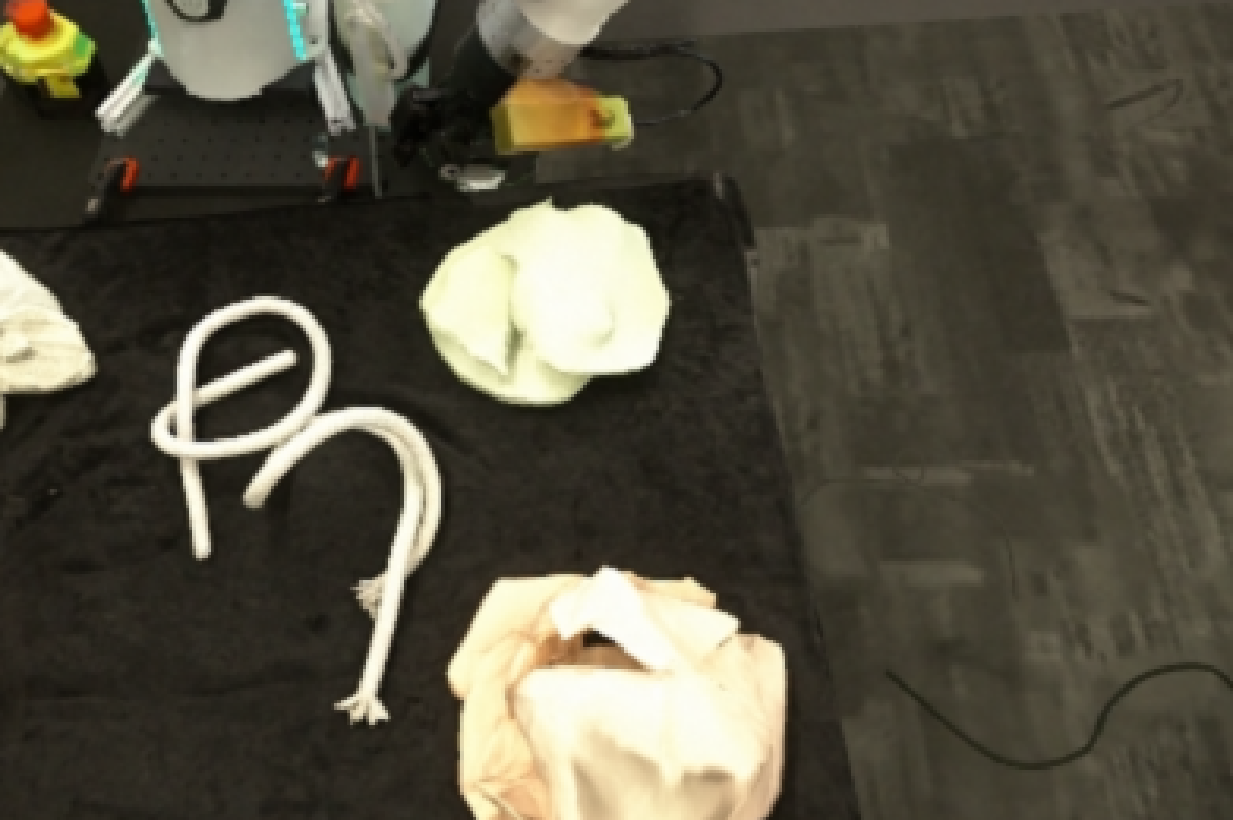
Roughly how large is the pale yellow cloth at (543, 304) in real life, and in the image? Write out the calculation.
Real size ≈ 18.2 cm
Endpoints: (435, 349), (652, 259)
Apparent size = sqrt((652 - 435)^2 + (349 - 259)^2) = 235 px
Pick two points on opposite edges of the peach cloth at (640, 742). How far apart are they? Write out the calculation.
Real size ≈ 19.6 cm
Endpoints: (460, 742), (785, 742)
Apparent size = 785 - 460 = 325 px
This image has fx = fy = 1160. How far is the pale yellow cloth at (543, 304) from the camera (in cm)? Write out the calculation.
Depth = focal length * real size / apparent size = 1160 * 18.2 / 235 = 89.8 cm
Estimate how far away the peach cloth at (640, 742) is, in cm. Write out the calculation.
Depth = focal length * real size / apparent size = 1160 * 19.6 / 325 = 70.0 cm
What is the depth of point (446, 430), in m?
0.863
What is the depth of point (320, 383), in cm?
87.4
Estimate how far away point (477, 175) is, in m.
1.124
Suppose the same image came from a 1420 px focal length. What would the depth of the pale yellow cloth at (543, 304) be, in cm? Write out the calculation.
Depth = focal length * real size / apparent size = 1420 * 18.2 / 235 = 110.0 cm
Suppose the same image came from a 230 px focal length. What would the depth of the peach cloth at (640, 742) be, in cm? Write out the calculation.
Depth = focal length * real size / apparent size = 230 * 19.6 / 325 = 13.9 cm
